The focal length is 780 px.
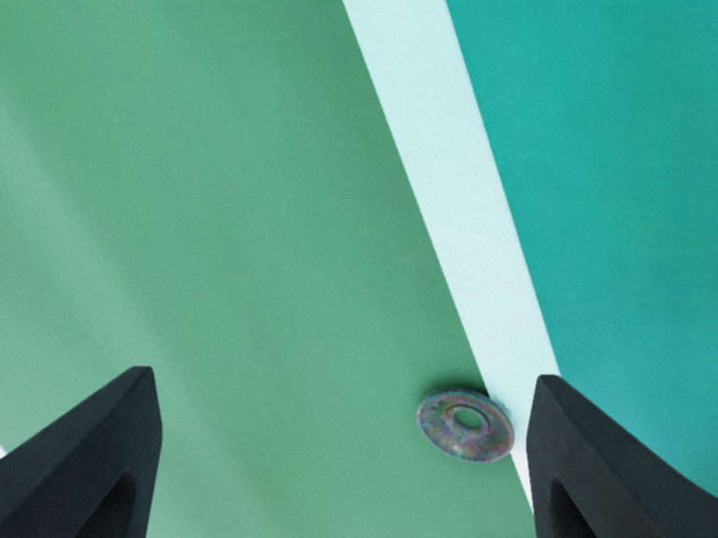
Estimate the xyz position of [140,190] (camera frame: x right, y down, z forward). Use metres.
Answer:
(-0.088, -0.032, 0.312)

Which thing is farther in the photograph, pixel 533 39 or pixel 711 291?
pixel 711 291

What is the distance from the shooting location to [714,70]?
207mm

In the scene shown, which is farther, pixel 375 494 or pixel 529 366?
pixel 375 494

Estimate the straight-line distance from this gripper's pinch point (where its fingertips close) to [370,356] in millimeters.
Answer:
206

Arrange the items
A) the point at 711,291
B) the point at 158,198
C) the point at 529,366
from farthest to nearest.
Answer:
1. the point at 158,198
2. the point at 529,366
3. the point at 711,291

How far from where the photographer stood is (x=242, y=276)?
0.320 m

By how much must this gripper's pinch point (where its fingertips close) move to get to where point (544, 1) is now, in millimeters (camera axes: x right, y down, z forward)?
(53, -93, 96)

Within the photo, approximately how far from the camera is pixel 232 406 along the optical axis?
37.7 centimetres

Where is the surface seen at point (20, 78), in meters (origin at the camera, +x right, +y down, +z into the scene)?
(-0.131, -0.073, 0.300)

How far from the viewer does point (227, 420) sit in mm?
385

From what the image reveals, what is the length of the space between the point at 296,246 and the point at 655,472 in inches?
8.96

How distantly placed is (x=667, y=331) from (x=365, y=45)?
0.137 meters

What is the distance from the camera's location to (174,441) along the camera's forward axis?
0.414 metres

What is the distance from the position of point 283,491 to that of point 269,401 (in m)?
0.068

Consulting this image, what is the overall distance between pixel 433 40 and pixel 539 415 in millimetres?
148

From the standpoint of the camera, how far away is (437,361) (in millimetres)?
309

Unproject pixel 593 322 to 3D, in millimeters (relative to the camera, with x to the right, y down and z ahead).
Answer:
(81, 19, 269)

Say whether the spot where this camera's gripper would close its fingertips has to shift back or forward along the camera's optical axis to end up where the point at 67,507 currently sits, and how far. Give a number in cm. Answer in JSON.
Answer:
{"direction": "back", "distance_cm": 3.4}

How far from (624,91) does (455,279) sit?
0.295 ft

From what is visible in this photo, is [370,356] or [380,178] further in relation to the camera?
[370,356]

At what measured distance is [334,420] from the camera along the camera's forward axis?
355mm

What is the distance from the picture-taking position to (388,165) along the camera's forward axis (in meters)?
0.263

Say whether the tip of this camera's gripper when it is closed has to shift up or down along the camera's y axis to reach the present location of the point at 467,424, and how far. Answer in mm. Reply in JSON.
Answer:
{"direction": "down", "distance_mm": 45}

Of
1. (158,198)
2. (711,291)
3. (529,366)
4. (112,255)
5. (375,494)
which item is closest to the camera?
(711,291)

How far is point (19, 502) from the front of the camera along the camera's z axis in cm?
7.2

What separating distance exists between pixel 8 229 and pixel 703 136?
0.963 ft
